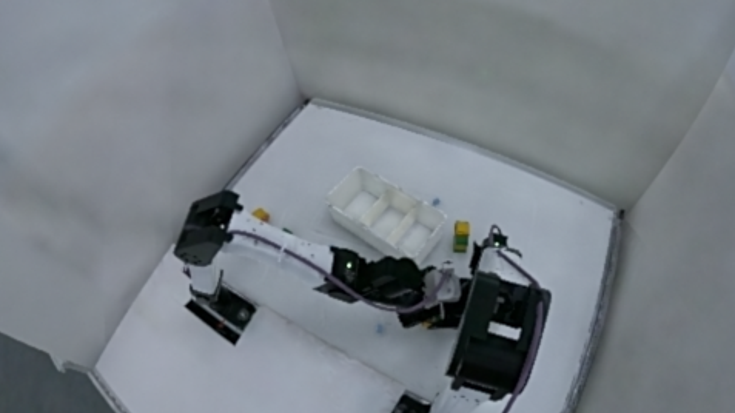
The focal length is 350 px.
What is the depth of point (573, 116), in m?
0.739
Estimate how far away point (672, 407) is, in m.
0.309
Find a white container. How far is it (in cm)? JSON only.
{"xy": [359, 205], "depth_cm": 96.2}
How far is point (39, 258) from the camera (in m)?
0.600
